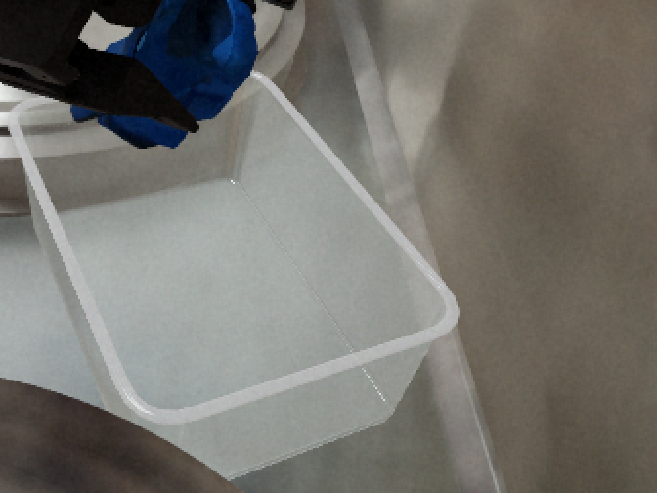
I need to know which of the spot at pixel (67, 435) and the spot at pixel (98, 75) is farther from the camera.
The spot at pixel (67, 435) is further away.
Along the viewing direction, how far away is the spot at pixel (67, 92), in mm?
Looks like 271 mm.
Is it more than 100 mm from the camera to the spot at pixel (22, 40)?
Yes.
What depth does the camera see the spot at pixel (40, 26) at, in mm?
245 mm or so.
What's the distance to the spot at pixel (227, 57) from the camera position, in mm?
Looks like 299 mm.
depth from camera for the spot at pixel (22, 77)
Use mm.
Approximately 276 mm.
